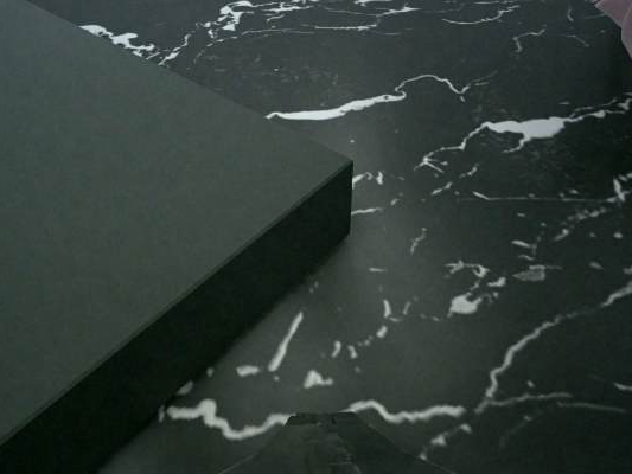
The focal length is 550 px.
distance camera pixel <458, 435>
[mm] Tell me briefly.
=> Pixel <458, 435> sits 114 millimeters from the camera.
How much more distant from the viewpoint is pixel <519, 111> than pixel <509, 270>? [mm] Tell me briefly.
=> The distance from the camera to pixel <519, 111> exceeds that to pixel <509, 270> by 52 millimeters.
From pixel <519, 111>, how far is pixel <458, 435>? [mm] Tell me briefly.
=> The distance from pixel <519, 111> to pixel <458, 435> is 126 millimeters.
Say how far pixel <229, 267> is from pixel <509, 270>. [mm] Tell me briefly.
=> distance from pixel <229, 267> to pixel <509, 270> is roughly 76 millimeters
